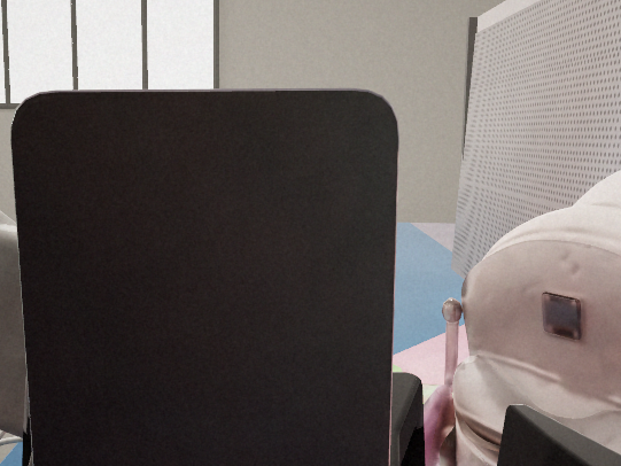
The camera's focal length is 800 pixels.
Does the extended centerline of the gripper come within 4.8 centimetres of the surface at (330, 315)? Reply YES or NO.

YES.

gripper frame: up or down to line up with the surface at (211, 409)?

Down.

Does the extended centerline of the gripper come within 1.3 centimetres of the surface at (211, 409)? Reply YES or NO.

NO.

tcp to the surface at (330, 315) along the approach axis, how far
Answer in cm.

4.6 centimetres.

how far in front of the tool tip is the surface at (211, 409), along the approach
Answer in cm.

4.1 centimetres.

